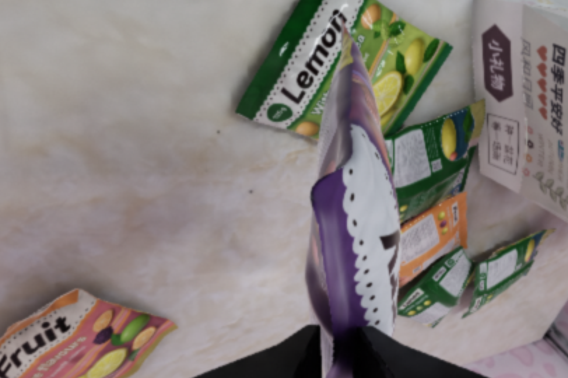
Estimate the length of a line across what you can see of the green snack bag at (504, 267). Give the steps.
Actual size ≈ 16.7 cm
Edge pixels: (473, 291), (557, 228)
Size in pixels = √((557 - 473)² + (291 - 228)²) = 105 px
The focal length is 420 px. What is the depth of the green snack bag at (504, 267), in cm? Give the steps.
Distance from the camera = focal length · actual size / size in pixels = 420 · 16.7 / 105 = 66.8 cm
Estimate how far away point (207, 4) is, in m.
0.307
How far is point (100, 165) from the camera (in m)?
0.338
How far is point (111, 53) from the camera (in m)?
0.299
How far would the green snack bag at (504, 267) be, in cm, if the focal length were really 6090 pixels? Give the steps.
Distance from the camera = focal length · actual size / size in pixels = 6090 · 16.7 / 105 = 968.6 cm
